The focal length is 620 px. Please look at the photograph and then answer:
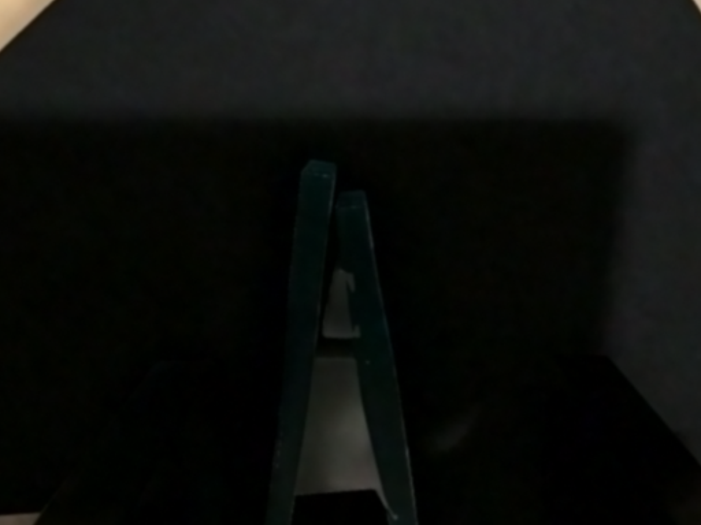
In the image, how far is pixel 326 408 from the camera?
0.081 m

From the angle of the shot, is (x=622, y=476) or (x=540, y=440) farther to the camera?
(x=540, y=440)

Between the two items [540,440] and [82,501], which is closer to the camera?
[82,501]

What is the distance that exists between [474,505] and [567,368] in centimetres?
3.6

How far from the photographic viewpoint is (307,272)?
76mm

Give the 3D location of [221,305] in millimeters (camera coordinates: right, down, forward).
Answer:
(-18, 6, 89)

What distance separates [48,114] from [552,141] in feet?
0.216

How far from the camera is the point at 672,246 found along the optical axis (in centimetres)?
8.5

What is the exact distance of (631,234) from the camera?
0.278ft

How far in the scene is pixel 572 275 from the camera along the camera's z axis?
0.285 feet

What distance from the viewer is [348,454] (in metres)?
0.083

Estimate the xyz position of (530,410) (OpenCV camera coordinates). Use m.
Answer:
(0.027, 0.022, 0.093)

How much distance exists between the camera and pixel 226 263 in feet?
0.285

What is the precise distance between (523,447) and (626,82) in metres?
0.055

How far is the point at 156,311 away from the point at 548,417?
0.179ft

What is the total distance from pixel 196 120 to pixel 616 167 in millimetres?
56

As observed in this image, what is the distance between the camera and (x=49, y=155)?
0.083 m

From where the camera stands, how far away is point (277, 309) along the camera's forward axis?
8.9 centimetres

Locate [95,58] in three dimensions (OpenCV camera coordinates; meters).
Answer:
(-0.032, -0.026, 0.079)

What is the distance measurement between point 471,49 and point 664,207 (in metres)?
0.034
